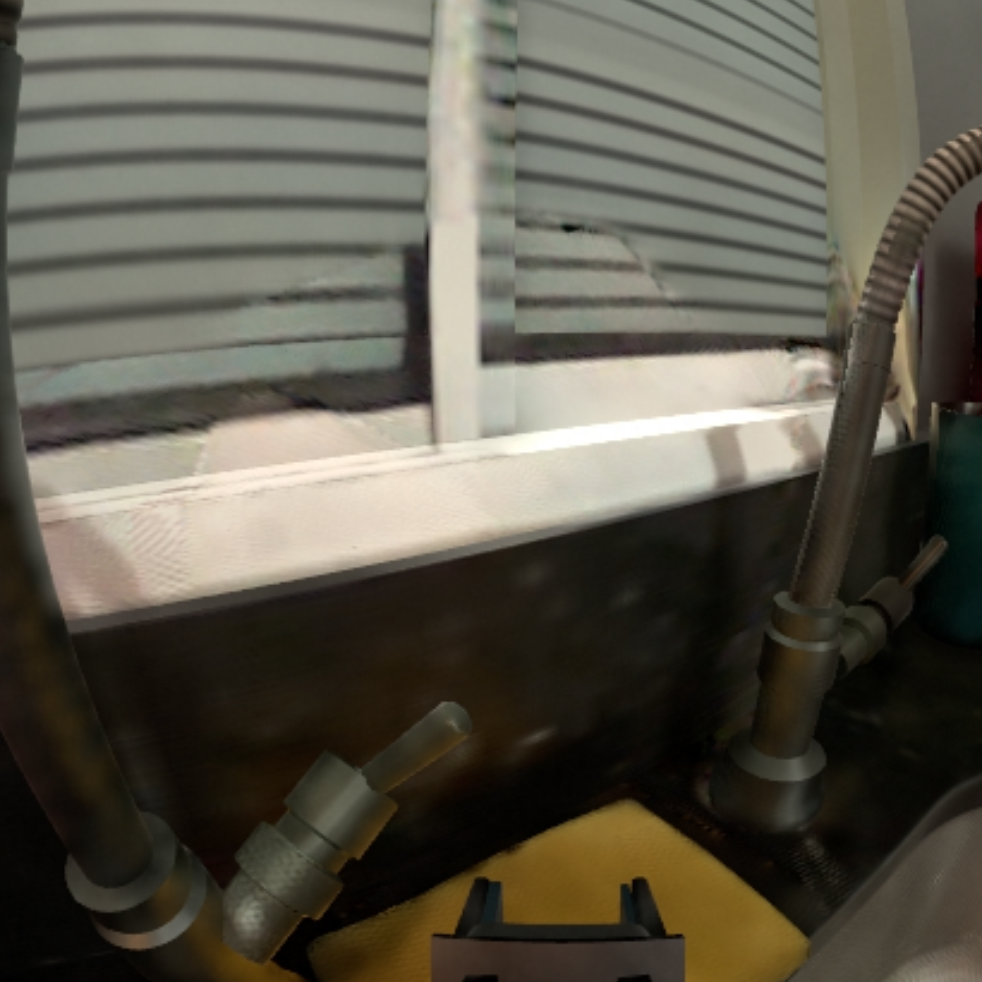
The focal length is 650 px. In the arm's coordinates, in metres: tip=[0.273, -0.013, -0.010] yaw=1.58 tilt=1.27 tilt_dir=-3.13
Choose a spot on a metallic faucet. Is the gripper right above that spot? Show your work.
Metallic faucet: pixel (817, 650)
Where the gripper would land: (560, 966)
Offset right in the picture ≈ 0.089 m
Offset up in the picture ≈ 0.078 m
Picture right, in the arm's axes = (cos(yaw), sin(yaw)) = (cos(1.58), sin(1.58)) = (-0.009, 1.000)
Picture up, in the arm's axes = (-sin(yaw), cos(yaw)) = (-1.000, -0.009)
Move = offset right × picture right + offset up × picture up = 0.089 × (-0.009, 1.000) + 0.078 × (-1.000, -0.009) = (-0.079, 0.088) m
Goal = tip + move = (0.273, -0.013) + (-0.079, 0.088) = (0.194, 0.075) m
Length of the move = √((-0.079)² + 0.088²) = 0.118 m
Lined up (within 0.02 m)? 0.118 ≥ 0.02, so no
